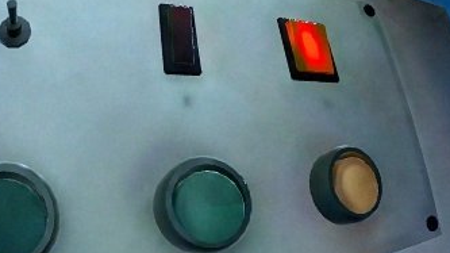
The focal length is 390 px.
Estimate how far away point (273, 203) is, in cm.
13.4
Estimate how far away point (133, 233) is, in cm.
11.0
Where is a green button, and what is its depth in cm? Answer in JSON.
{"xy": [8, 237], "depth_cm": 8.5}
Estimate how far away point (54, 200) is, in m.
0.10
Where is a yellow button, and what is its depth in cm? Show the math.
Location: (356, 179)
Edges: (346, 158), (364, 213)
Size in the image = sqrt((364 - 346)^2 + (213 - 158)^2) = 58 px
Actual size: about 2.2 cm
Depth = focal length * actual size / size in the image = 390 * 2.2 / 58 = 14.8 cm
